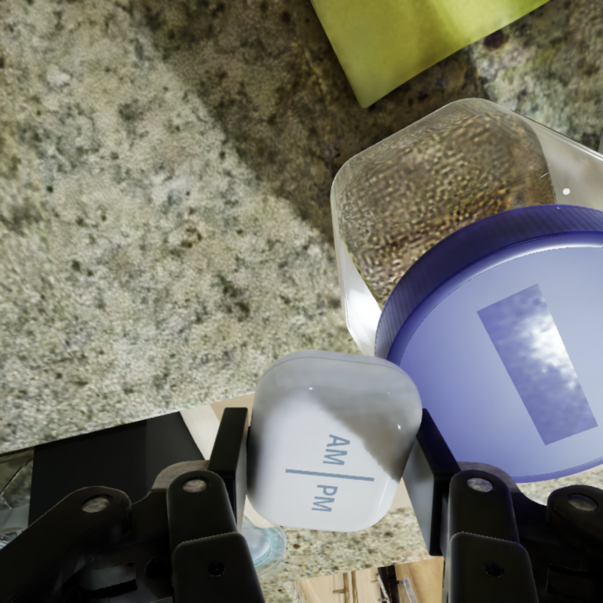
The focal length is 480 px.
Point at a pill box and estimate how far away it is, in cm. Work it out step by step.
Location: (314, 447)
Edge pixels: (247, 431), (410, 451)
Span in the image = √((410 − 247)² + (451 − 431)²) = 164 px
True span ≈ 4.3 cm
Depth = focal length × true span ÷ span in the image = 480 × 4.3 ÷ 164 = 12.6 cm
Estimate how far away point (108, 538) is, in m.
0.09
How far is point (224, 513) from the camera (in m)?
0.09
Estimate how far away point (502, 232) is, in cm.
15.5
